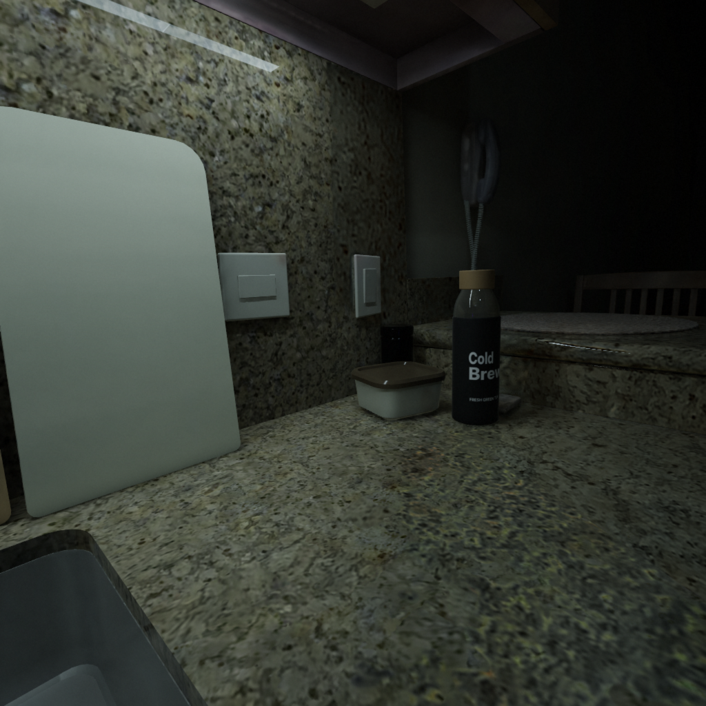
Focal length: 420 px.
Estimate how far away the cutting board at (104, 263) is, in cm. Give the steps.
Physical size ≈ 41.2 cm
Edges: (86, 122), (133, 485)
Apparent size = √((133 − 86)² + (485 − 122)²) = 366 px
Depth = focal length × physical size / apparent size = 420 × 41.2 / 366 = 47.3 cm
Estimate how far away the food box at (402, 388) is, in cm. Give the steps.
Physical size ≈ 14.3 cm
Edges: (357, 396), (441, 383)
Apparent size = √((441 − 357)² + (396 − 383)²) = 85 px
Depth = focal length × physical size / apparent size = 420 × 14.3 / 85 = 70.7 cm
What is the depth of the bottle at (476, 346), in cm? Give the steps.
Physical size ≈ 20.1 cm
Edges: (475, 425), (477, 289)
Apparent size = √((477 − 475)² + (425 − 289)²) = 136 px
Depth = focal length × physical size / apparent size = 420 × 20.1 / 136 = 62.1 cm
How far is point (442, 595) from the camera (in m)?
0.30
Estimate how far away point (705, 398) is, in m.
0.56
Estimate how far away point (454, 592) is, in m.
0.30
